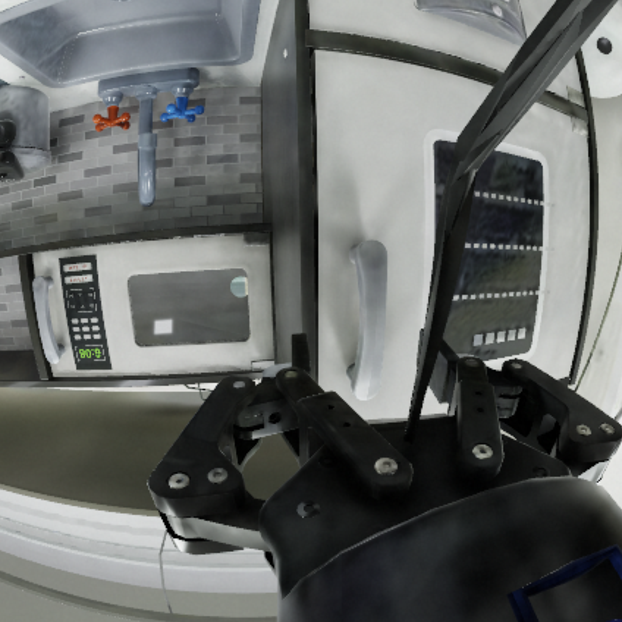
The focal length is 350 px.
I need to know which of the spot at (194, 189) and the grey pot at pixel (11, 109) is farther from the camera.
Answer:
The spot at (194, 189).
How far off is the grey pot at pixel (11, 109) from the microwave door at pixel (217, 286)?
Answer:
335 mm.
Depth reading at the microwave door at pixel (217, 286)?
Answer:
360 mm.
